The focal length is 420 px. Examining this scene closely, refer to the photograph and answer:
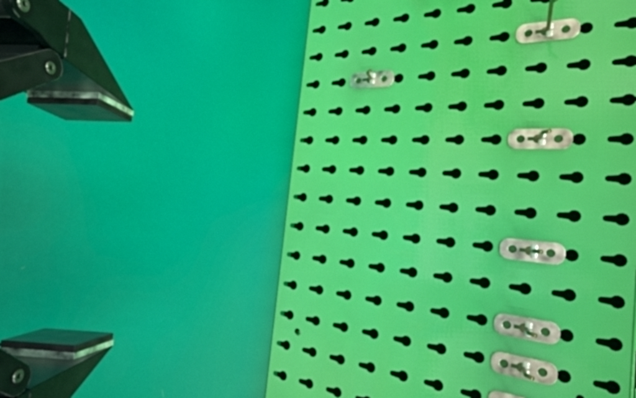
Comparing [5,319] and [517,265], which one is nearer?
[5,319]

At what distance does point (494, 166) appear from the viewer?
590 millimetres

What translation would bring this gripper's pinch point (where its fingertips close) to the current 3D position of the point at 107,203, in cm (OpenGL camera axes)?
(-13.3, 0.4, -27.4)

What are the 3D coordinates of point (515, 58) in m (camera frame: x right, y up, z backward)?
(0.278, 0.197, -0.595)

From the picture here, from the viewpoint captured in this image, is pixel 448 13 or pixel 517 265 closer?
pixel 517 265

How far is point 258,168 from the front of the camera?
2.168 feet

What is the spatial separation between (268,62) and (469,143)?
331 mm

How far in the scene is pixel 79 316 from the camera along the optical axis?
417 mm

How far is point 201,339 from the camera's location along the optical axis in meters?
0.57

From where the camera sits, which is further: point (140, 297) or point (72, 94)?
point (140, 297)

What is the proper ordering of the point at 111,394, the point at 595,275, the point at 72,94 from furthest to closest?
the point at 595,275, the point at 111,394, the point at 72,94

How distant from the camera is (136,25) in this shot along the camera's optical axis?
45.4 centimetres

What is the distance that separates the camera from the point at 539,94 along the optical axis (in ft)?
1.89

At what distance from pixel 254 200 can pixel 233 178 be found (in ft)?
0.21

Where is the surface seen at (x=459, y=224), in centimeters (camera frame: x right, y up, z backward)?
(20.2, -3.6, -60.3)

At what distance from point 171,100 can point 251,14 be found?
0.21 meters

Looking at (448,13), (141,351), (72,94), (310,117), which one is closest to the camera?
(72,94)

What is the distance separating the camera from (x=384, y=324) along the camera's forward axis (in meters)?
0.64

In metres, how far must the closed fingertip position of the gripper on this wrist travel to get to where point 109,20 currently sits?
0.35

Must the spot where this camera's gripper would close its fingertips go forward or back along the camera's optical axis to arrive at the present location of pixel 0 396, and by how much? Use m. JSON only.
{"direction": "back", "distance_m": 0.060}

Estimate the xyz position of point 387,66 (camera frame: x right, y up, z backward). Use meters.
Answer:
(0.112, 0.215, -0.684)

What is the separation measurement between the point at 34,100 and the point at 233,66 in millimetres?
479

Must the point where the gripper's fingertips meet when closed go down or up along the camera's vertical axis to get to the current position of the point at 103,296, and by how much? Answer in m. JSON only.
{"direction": "down", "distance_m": 0.093}

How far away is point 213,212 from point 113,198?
0.15m

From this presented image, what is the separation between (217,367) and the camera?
60.4cm

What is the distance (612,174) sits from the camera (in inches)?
20.71

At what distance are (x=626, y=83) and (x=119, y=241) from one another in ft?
2.08
